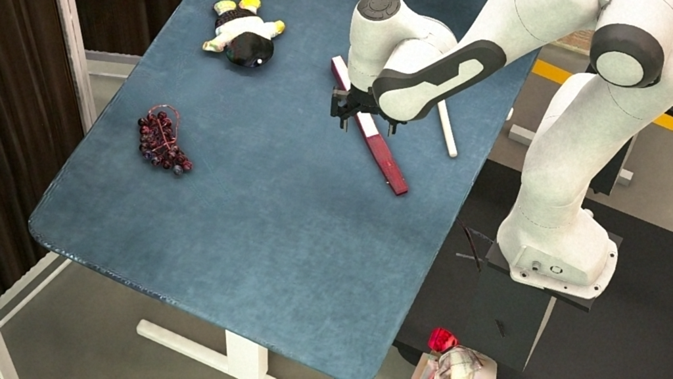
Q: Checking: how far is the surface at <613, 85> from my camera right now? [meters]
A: 1.92 metres
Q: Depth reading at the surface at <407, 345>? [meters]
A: 2.90 metres
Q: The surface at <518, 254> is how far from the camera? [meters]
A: 2.32 metres
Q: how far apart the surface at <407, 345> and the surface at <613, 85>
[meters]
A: 1.13 metres
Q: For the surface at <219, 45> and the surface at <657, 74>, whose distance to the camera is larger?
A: the surface at <219, 45>
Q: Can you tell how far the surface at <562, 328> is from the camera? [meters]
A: 2.94 metres
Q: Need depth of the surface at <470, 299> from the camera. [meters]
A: 2.97 metres
